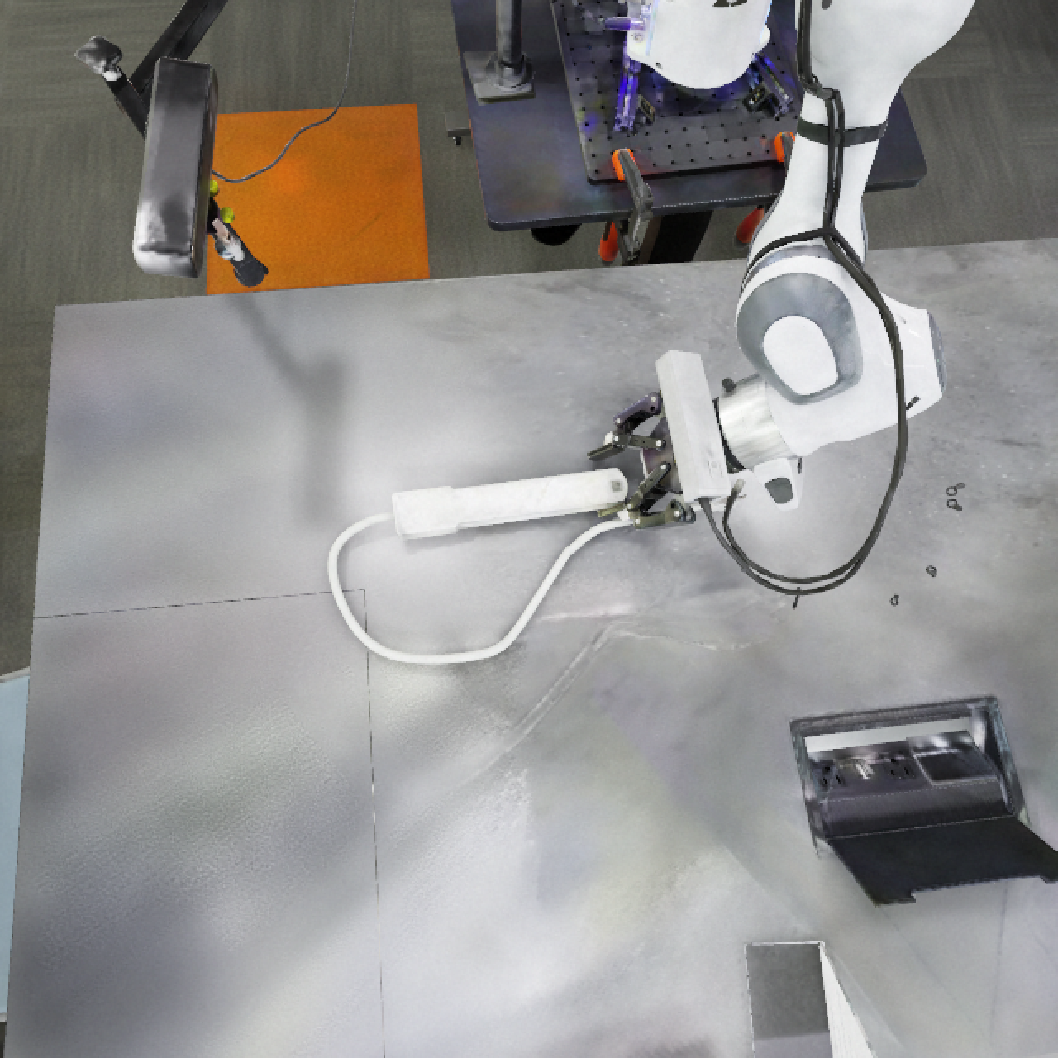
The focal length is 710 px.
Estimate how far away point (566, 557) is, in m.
0.782
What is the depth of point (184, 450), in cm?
81.5
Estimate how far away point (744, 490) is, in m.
0.820
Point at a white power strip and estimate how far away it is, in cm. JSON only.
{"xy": [549, 500], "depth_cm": 78.1}
